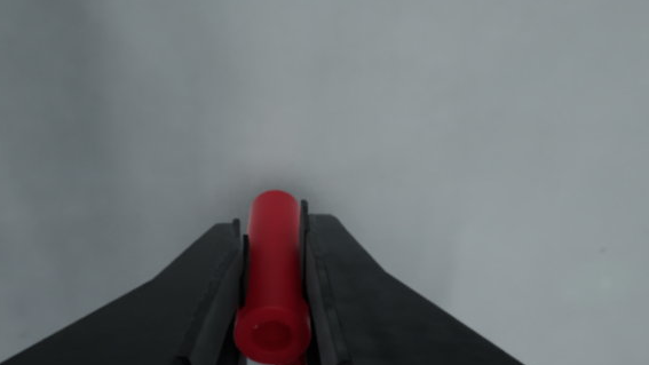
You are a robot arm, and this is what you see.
the marker near x=274, y=250 camera depth - 11.0 cm
the spot at x=561, y=126 camera depth - 13.9 cm
the spot at x=109, y=155 camera depth - 13.3 cm
the spot at x=608, y=267 camera depth - 16.1 cm
the spot at x=393, y=284 camera depth - 7.5 cm
the spot at x=459, y=316 camera depth - 16.5 cm
less depth (the spot at x=77, y=93 vs the spot at x=317, y=264) - The spot at x=317, y=264
the spot at x=317, y=264 distance from the marker near x=274, y=250 - 3.1 cm
